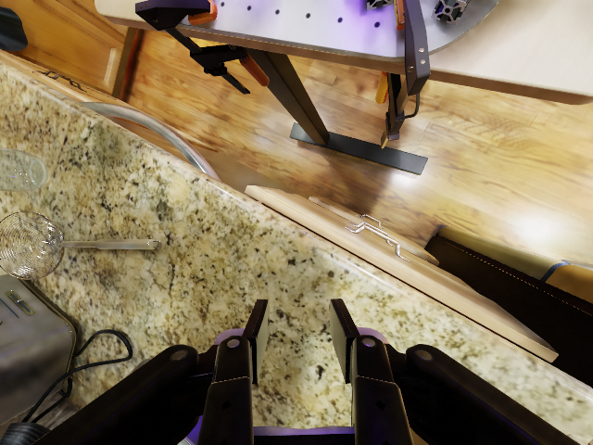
The metal utensil at 125,242 — depth?
A. 61.2cm
B. 37.9cm
B
The spot at pixel 184,34 — depth?
A. 15.9cm
B. 32.1cm
C. 64.8cm
D. 130.5cm
B
The spot at pixel 225,393 — depth?
A. 1.4cm
B. 5.7cm
C. 2.8cm
D. 11.5cm
B
The spot at pixel 523,400 — depth?
A. 23.5cm
B. 40.9cm
C. 71.3cm
A
The spot at pixel 188,60 — depth?
A. 89.7cm
B. 209.2cm
C. 137.0cm
C
The spot at pixel 273,168 — depth?
A. 125.4cm
B. 78.3cm
A
Camera-wise, the spot at pixel 352,267 or the spot at pixel 190,196, which is closer?
A. the spot at pixel 190,196
B. the spot at pixel 352,267
B
What's the as-the-crow-flies distance from the metal utensil at 125,242 to the spot at pixel 225,393?
A. 28.5cm
B. 42.7cm
C. 64.2cm
B
